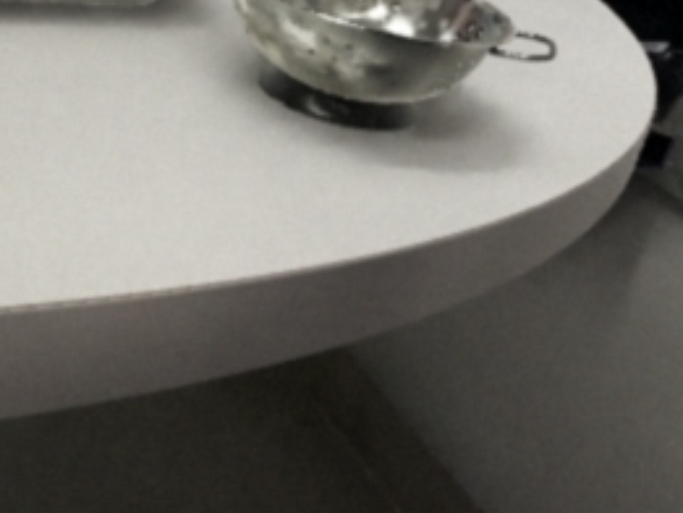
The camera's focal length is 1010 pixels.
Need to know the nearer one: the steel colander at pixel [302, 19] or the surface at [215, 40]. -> The nearer one is the steel colander at pixel [302, 19].
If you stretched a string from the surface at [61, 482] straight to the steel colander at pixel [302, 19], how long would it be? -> It comes to 39.3 inches.
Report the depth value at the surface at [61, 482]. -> 47.3 inches, roughly.
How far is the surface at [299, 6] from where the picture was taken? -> Depth: 11.4 inches.
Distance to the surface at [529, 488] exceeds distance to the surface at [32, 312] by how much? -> Just about 34.2 inches.
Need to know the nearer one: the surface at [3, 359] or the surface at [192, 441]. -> Closer: the surface at [3, 359]
